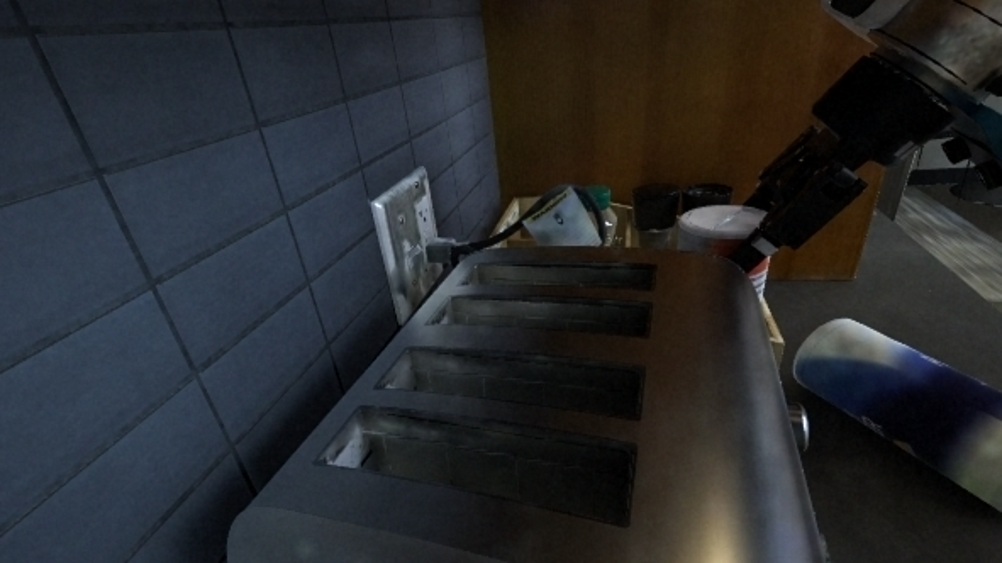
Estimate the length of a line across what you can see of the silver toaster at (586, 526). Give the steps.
True size ≈ 22.1 cm
Opposite edges: (230, 526), (816, 526)
Size in the image = 816 - 230 = 586 px
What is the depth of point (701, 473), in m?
0.185
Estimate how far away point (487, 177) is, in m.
0.698
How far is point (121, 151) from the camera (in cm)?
19.9
